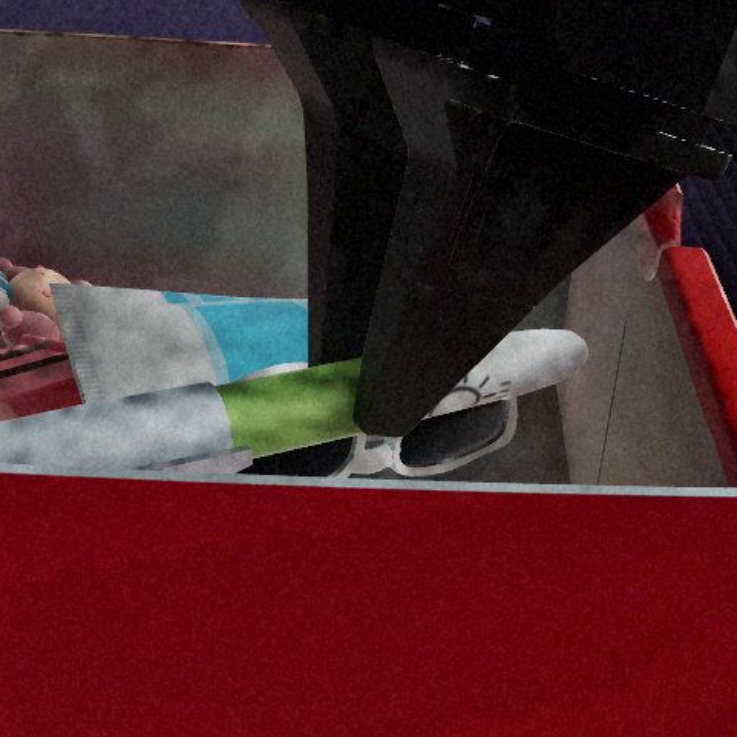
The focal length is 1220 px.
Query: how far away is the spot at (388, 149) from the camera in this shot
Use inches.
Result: 9.3 inches.
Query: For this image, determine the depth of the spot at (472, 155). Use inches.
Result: 7.6 inches.
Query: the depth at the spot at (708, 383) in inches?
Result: 8.0 inches.
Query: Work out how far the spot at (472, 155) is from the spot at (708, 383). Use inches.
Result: 2.2 inches.
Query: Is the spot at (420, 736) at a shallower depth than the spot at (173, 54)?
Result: Yes.
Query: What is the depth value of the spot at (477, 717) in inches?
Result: 7.9 inches.
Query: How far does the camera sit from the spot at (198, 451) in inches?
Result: 8.5 inches.
